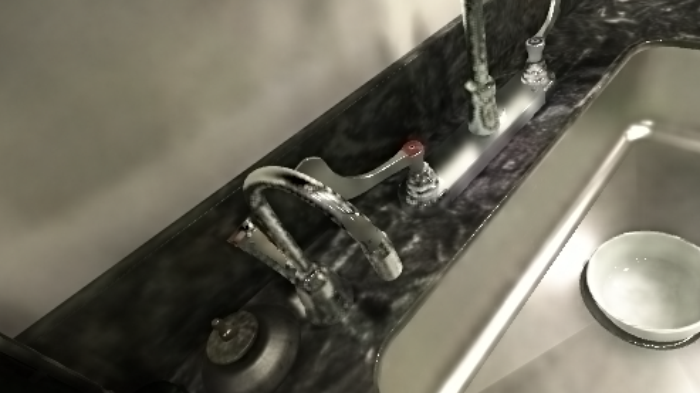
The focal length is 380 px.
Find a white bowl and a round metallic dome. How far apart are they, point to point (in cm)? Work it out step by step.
White bowl: pixel (639, 298), depth ≈ 41.8 cm
Round metallic dome: pixel (243, 358), depth ≈ 27.5 cm
Gap in the image plane ≈ 37.4 cm
Depth gap = 41.8 − 27.5 = 14.3 cm
Straight-line distance = √(gap in the image plane² + depth gap²) = √(37.4² + 14.3²) = 40.0 cm
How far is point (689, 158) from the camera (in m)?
0.514
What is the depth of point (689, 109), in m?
0.517
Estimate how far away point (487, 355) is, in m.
0.392
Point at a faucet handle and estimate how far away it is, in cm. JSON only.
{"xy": [337, 180], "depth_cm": 30.2}
